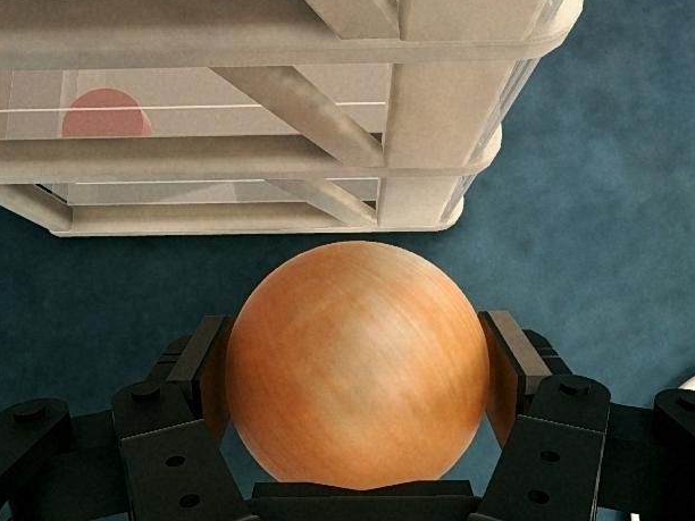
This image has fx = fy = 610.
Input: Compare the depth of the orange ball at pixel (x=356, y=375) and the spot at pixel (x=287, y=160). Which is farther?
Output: The spot at pixel (x=287, y=160)
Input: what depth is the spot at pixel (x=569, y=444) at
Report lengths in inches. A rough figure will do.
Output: 3 inches
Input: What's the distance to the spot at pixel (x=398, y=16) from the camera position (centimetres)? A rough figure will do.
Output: 10 centimetres
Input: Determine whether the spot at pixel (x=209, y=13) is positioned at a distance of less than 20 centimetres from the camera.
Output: Yes
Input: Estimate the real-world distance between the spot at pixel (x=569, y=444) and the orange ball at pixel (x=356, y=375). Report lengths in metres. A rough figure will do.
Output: 0.04 metres
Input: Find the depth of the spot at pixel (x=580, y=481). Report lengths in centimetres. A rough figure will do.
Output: 8 centimetres
